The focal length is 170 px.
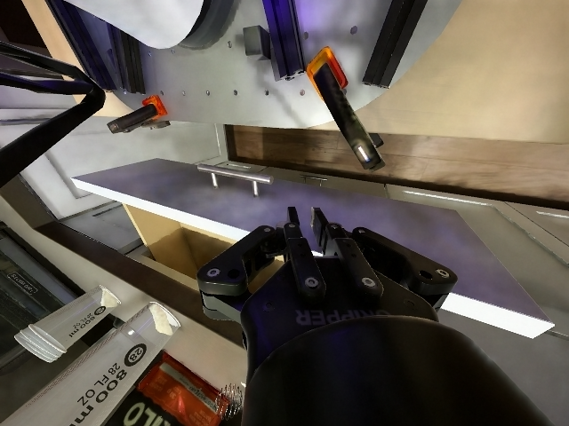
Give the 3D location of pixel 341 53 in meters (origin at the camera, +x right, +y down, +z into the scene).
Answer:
(0.049, -0.135, 0.144)

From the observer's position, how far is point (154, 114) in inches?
9.50

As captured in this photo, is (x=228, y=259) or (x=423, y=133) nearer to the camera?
(x=228, y=259)

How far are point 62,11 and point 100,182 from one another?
21.2 centimetres

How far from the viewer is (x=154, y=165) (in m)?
0.371

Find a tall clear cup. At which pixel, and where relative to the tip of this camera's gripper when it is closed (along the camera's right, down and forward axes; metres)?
[148, 328], offset (-0.229, 0.177, 0.091)

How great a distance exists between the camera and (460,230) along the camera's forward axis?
0.631 feet

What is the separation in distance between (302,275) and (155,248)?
482mm

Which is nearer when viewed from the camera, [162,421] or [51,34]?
[51,34]

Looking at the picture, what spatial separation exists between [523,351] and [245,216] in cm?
44.0

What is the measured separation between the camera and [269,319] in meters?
0.064

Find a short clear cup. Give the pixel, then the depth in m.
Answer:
[58, 325], 0.358 m

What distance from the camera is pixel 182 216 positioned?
0.719ft

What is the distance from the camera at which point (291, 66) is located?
148 millimetres

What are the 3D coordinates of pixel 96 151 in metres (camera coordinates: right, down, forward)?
(-0.590, -0.194, 0.533)

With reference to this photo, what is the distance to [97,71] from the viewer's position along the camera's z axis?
0.235 metres

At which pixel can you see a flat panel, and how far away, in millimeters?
[548, 223], 535 millimeters

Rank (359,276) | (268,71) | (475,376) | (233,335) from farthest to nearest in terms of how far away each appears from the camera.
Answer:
(233,335)
(268,71)
(359,276)
(475,376)

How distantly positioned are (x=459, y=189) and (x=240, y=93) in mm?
1064

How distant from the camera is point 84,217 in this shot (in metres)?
0.511
